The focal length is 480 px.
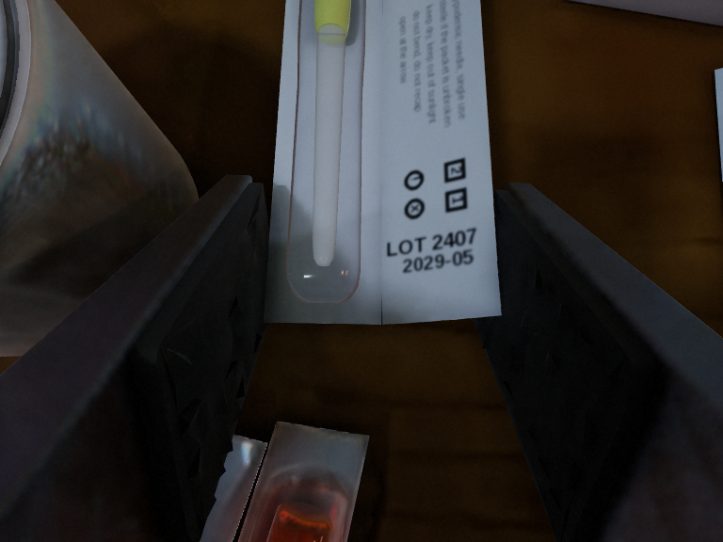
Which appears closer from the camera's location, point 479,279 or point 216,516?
point 479,279

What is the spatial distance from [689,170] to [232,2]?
11.4 cm

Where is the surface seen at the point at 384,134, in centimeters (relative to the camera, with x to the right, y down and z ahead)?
(0.4, -2.4, 8.3)

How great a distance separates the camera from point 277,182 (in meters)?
0.08

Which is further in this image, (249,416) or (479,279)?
(249,416)

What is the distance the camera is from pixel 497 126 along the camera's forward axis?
110 mm

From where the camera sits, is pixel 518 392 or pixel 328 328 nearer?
pixel 518 392

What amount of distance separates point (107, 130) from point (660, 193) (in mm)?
111

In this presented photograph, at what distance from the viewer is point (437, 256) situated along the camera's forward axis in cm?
7.2

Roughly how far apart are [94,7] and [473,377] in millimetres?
123

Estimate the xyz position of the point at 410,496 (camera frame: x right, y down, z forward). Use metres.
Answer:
(0.010, 0.045, 0.096)

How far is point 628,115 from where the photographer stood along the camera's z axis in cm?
11.1

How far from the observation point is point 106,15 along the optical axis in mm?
113

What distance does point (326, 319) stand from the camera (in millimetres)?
74

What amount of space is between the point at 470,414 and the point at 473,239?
0.149ft

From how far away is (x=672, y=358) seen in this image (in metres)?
0.04

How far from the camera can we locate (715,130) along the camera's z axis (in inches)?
4.36
